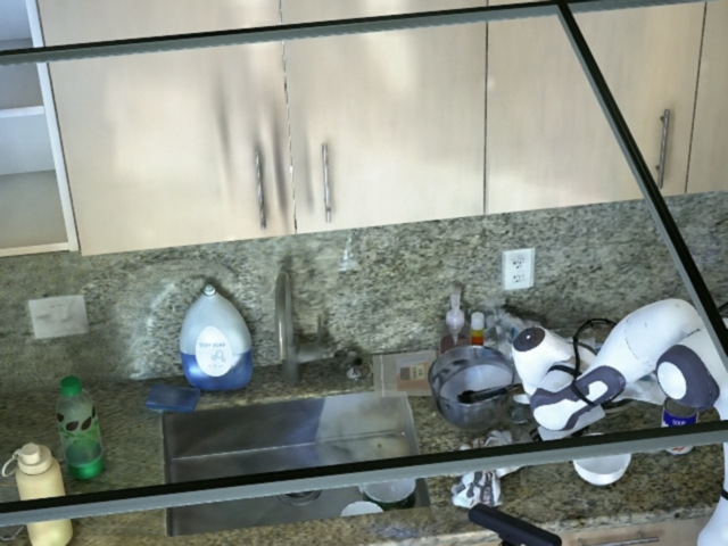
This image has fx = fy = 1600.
How far back from the lens is the metal mixing bowl at pixel (x=455, y=418)?
Answer:
3.48 m.
Depth estimate for the green plastic bottle at pixel (x=75, y=437), please.
Answer:
The camera is 3.39 m from the green plastic bottle at pixel (x=75, y=437).
The green plastic bottle at pixel (x=75, y=437) is how far from the spot at (x=554, y=428)?
Answer:
1.03 m or so.
Is the spot at (x=714, y=15) farther from the camera than the spot at (x=522, y=418), or is it the other way around?
Answer:
That would be the spot at (x=522, y=418).
Who's farther from the camera here, the spot at (x=404, y=140) or the spot at (x=340, y=322)?
Answer:
Farther: the spot at (x=340, y=322)
Report the depth value at the yellow water bottle at pixel (x=47, y=478).
Answer:
I'd estimate 3.19 m.
